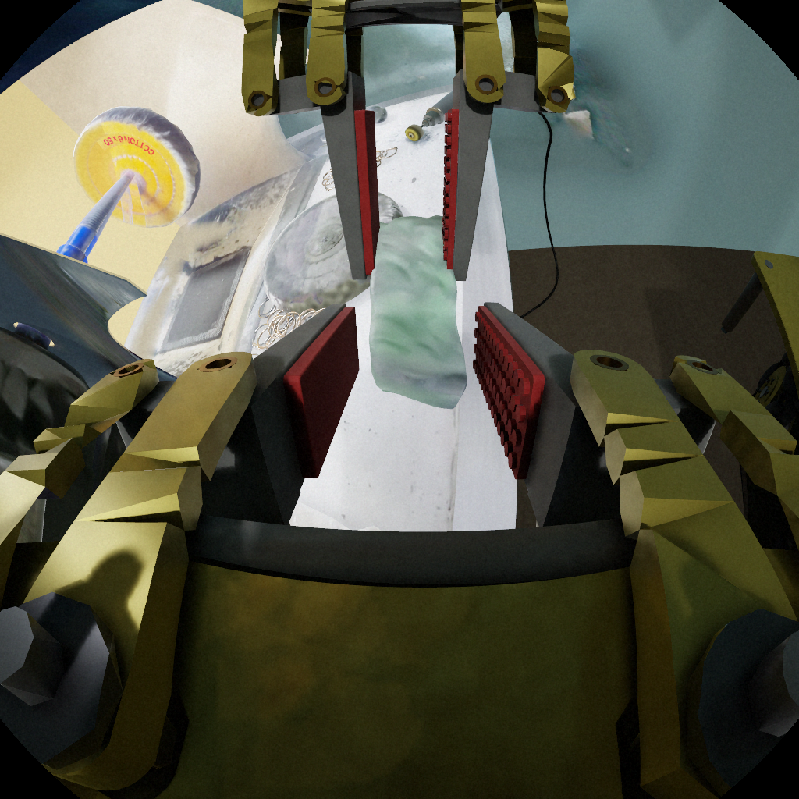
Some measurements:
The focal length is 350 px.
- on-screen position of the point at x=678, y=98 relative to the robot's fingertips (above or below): Above.
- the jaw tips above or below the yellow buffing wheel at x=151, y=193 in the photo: Below.
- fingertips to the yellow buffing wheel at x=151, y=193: 35.0 cm.
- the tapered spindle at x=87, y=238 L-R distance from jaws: 27.0 cm left.
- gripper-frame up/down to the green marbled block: 0.9 cm up.
